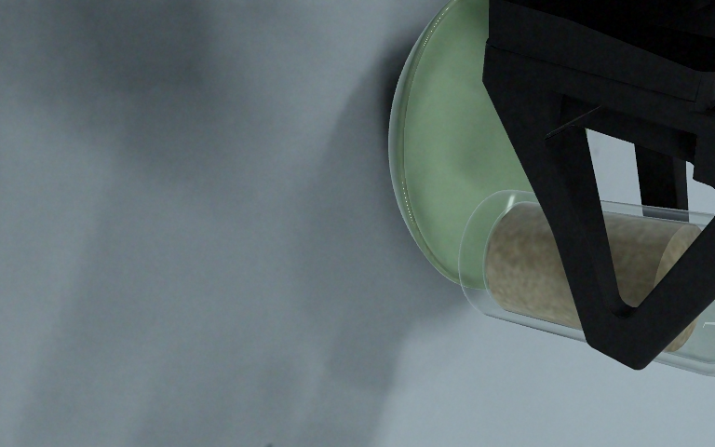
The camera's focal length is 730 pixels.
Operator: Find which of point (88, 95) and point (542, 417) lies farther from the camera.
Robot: Of point (88, 95) and point (542, 417), the one sitting further away is point (542, 417).
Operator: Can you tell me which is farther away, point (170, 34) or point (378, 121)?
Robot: Seen from the camera, of point (170, 34) and point (378, 121) the further one is point (378, 121).
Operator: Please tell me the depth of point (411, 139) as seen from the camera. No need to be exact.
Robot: The camera depth at point (411, 139) is 23 centimeters.
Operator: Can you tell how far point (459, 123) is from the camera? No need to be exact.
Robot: Point (459, 123) is at a depth of 25 centimeters.
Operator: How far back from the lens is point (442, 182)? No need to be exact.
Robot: Point (442, 182) lies at roughly 25 centimeters from the camera.
